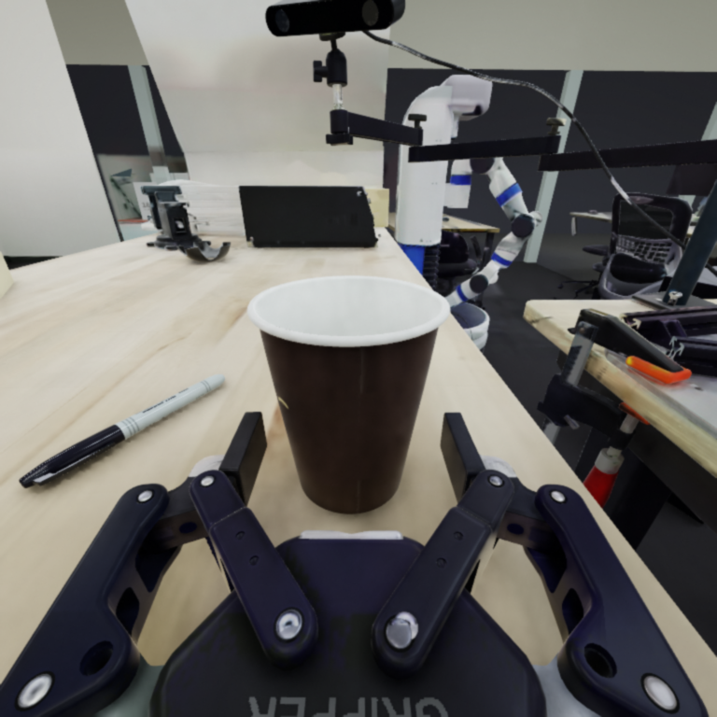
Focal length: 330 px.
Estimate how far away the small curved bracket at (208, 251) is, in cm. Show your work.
Real size ≈ 10.5 cm
Edges: (180, 251), (228, 251)
Size in the image = 228 - 180 = 48 px
Depth = focal length × real size / size in the image = 330 × 10.5 / 48 = 72.2 cm
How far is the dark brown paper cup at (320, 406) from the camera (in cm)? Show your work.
Real size ≈ 11.6 cm
Edges: (299, 479), (358, 275)
Size in the image = √((358 - 299)² + (479 - 275)²) = 212 px
Depth = focal length × real size / size in the image = 330 × 11.6 / 212 = 18.1 cm
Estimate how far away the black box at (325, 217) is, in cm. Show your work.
Real size ≈ 33.2 cm
Edges: (242, 217), (373, 217)
Size in the image = 373 - 242 = 131 px
Depth = focal length × real size / size in the image = 330 × 33.2 / 131 = 83.6 cm
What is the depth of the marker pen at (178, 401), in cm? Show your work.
Real size ≈ 8.1 cm
Edges: (122, 430), (224, 379)
Size in the image = √((224 - 122)² + (430 - 379)²) = 114 px
Depth = focal length × real size / size in the image = 330 × 8.1 / 114 = 23.4 cm
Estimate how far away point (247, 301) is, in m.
0.49
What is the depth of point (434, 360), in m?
0.33
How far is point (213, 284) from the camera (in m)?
0.58
